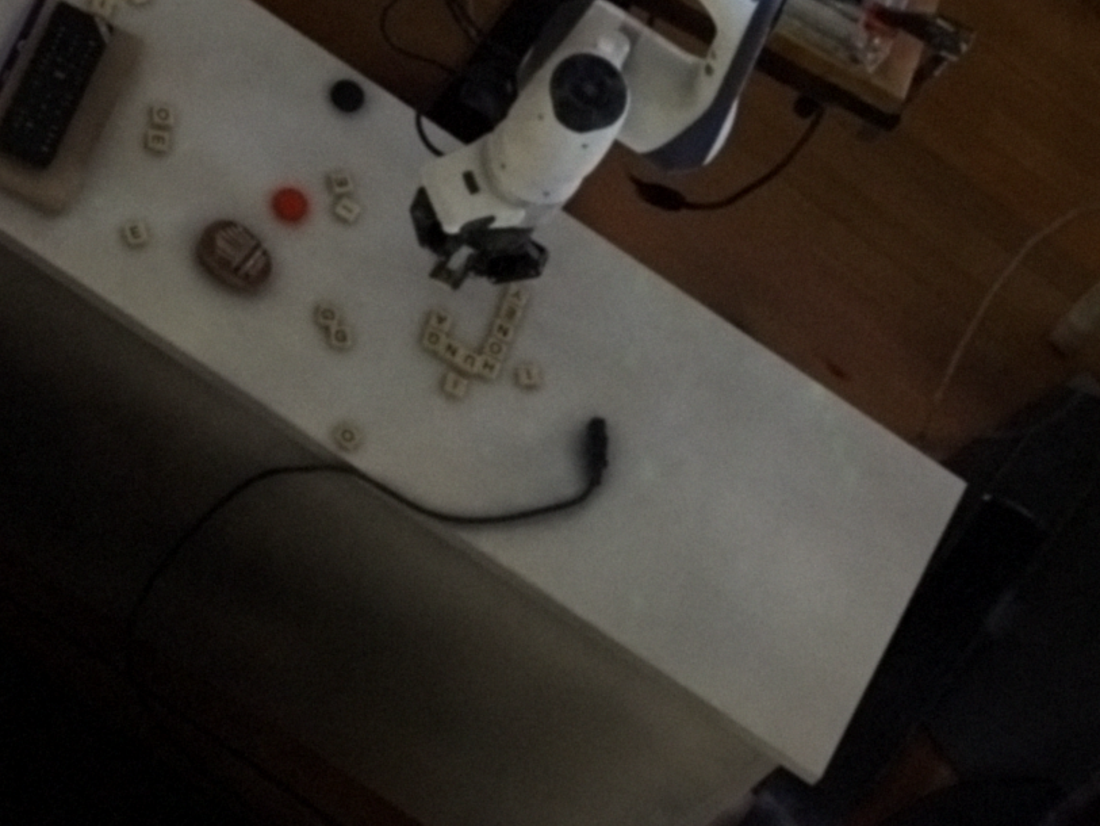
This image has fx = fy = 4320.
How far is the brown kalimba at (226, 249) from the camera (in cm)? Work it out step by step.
Actual size ≈ 7.1 cm
Edge pixels: (203, 232), (266, 280)
Size in pixels = √((266 − 203)² + (280 − 232)²) = 79 px
Depth = focal length × actual size ÷ size in pixels = 4320 × 7.1 ÷ 79 = 388.3 cm
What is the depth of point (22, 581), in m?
4.347
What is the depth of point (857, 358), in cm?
484.5
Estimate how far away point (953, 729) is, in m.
4.660
